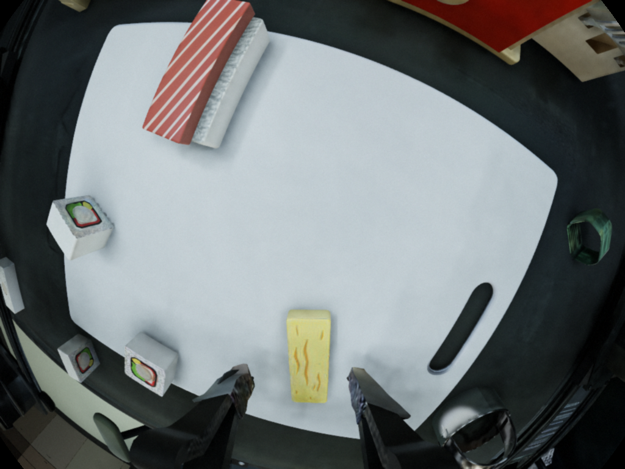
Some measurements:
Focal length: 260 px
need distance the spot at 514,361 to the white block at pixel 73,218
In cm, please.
Just about 36.9 centimeters.
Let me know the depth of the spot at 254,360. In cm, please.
16.2 centimeters from the camera.
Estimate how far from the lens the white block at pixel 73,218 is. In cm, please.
I'd estimate 11.2 centimeters.
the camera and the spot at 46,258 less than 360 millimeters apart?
yes
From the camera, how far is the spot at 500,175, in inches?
Estimated at 5.0 inches.
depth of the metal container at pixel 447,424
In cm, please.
Around 15.9 centimeters.
